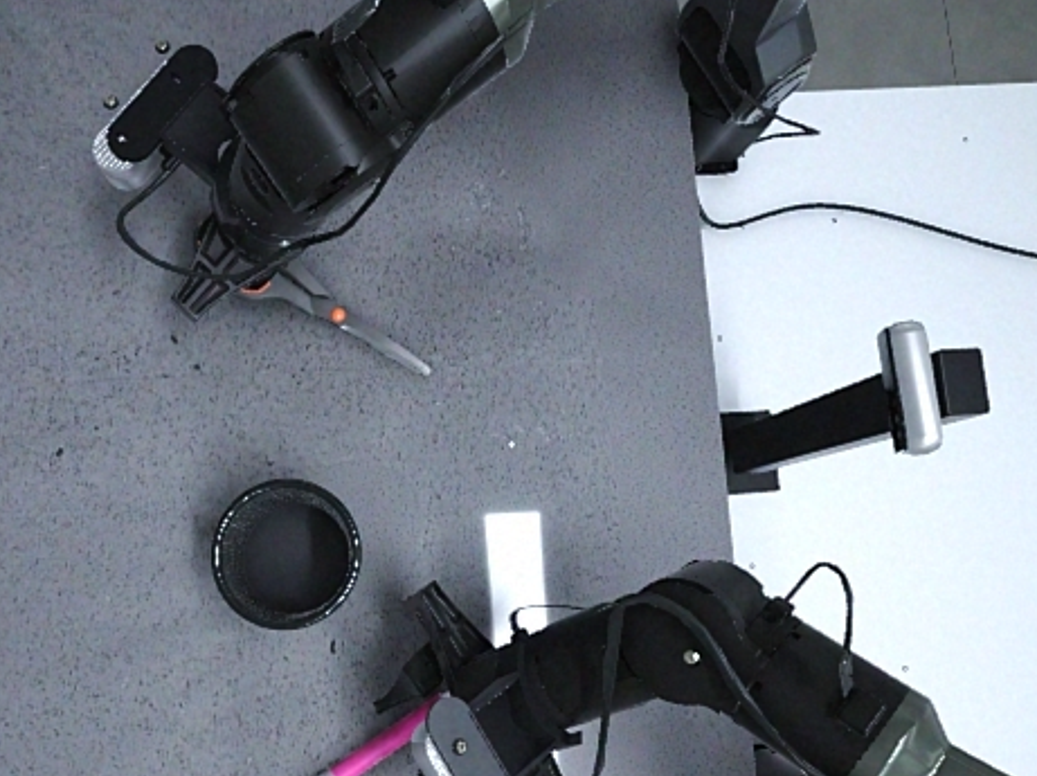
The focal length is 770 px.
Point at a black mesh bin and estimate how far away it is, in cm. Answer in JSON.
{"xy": [311, 547], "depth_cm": 55.0}
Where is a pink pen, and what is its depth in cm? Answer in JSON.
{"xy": [392, 741], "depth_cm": 53.1}
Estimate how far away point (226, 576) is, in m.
0.46
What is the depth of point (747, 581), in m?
0.37
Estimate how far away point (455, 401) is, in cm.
57.6
